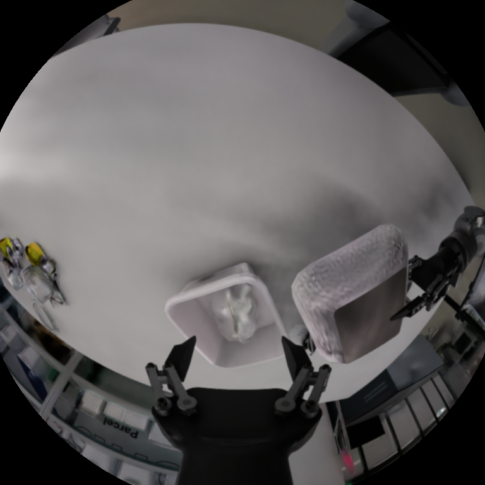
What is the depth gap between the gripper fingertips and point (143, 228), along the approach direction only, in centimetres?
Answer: approx. 13.1 centimetres
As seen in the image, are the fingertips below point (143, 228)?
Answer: yes
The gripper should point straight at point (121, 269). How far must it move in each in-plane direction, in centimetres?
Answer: 26.4 centimetres to the left; 3.9 centimetres up
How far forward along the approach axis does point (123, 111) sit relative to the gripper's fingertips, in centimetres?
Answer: approx. 4.9 centimetres
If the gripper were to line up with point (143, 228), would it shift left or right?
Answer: left
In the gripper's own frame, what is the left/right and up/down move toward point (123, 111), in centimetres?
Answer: 21.3 centimetres to the left; 34.0 centimetres up
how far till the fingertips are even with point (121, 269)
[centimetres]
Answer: approx. 16.4 centimetres
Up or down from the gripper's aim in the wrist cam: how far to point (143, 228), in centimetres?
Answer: 12.6 centimetres up
